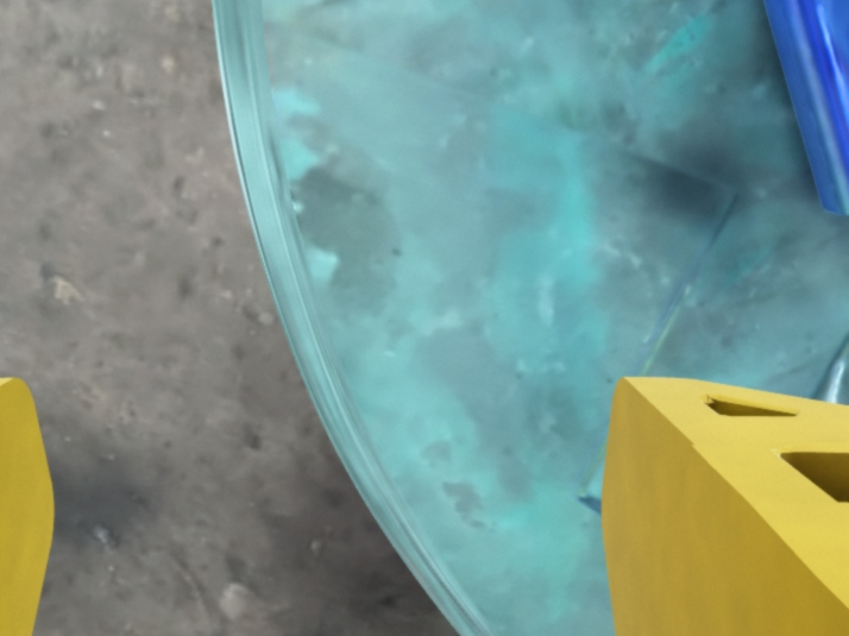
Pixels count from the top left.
The left-right offset of the spot at (834, 24) with respect to the end effector is 6.7 cm to the right.
Counting only the direction the gripper points, the spot at (836, 117) is ahead of the jaw tips by 7.6 cm.
The alignment correction needed for the spot at (832, 14) in the end effector's frame is 6.6 cm to the right and 1.1 cm up.
I need to move sideways to line up with the spot at (836, 117), and the move is 6.8 cm to the right.
The spot at (832, 14) has a depth from the camera of 14.2 cm.
In the camera picture, the jaws need to travel toward the spot at (834, 24) by going up.
